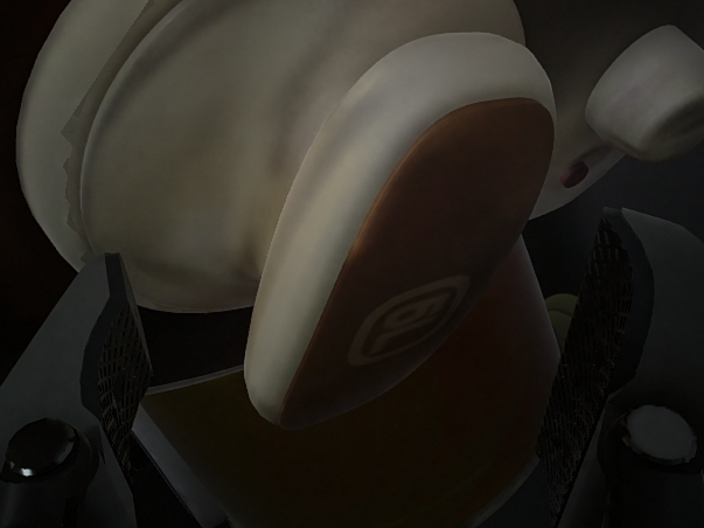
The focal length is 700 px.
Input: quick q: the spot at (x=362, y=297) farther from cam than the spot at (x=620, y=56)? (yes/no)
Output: no
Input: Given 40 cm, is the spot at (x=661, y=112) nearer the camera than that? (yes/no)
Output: yes
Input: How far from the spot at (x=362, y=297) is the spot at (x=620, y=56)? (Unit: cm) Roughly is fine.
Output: 10
